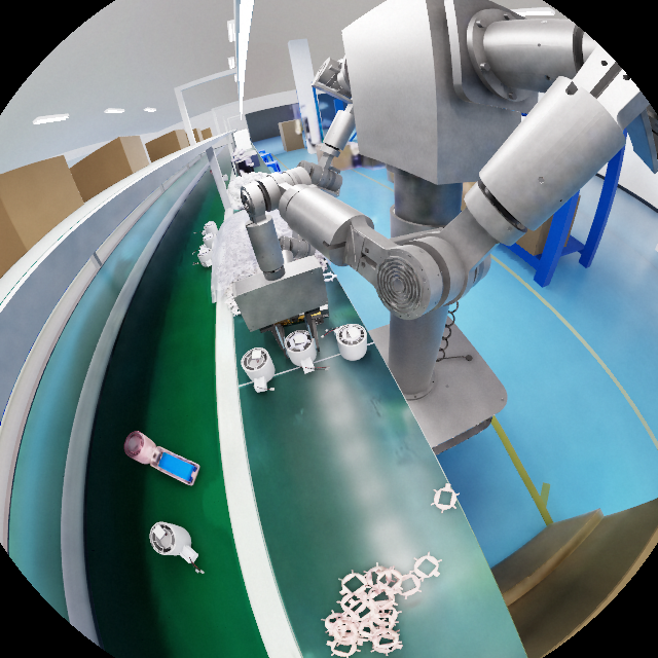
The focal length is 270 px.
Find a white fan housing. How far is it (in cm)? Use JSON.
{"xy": [306, 359], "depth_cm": 55.5}
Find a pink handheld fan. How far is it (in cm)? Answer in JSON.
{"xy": [134, 443], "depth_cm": 43.1}
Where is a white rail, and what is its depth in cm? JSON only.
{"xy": [249, 558], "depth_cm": 31.5}
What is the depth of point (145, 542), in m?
0.326
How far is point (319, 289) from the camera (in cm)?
46.2
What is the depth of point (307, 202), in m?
0.274
